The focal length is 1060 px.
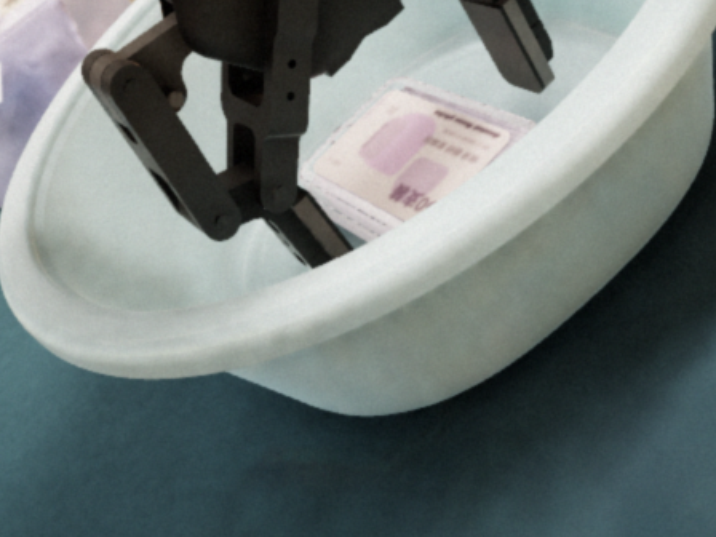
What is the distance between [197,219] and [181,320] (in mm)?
50

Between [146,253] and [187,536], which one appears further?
[146,253]

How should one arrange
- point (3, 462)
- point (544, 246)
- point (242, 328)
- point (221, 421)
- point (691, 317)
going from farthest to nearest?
point (3, 462) → point (221, 421) → point (691, 317) → point (544, 246) → point (242, 328)

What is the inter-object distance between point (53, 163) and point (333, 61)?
0.121 m

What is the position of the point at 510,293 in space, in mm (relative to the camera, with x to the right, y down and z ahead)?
(40, 6, 274)

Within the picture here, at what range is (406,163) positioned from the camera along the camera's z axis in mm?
354

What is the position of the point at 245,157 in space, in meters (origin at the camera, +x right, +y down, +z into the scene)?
(-0.034, -0.034, 0.324)

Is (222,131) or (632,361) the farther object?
(222,131)

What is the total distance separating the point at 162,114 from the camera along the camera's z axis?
28.5cm

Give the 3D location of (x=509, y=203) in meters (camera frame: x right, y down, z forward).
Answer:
(0.032, -0.014, 0.226)

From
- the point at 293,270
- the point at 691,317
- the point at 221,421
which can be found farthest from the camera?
the point at 293,270

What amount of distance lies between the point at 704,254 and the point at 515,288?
65 mm

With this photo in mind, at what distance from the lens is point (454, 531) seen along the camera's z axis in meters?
0.284

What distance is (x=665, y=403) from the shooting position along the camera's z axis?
0.900ft

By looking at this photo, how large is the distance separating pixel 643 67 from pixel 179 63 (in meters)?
0.127

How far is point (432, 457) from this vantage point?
0.305 meters

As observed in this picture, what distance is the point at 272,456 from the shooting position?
1.117 ft

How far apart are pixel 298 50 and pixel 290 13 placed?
0.038ft

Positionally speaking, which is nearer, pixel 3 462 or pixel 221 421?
pixel 221 421

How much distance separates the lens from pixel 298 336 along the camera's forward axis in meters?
0.240

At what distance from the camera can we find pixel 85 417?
40.9 cm

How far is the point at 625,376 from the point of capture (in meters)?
0.287

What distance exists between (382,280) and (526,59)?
0.142 metres
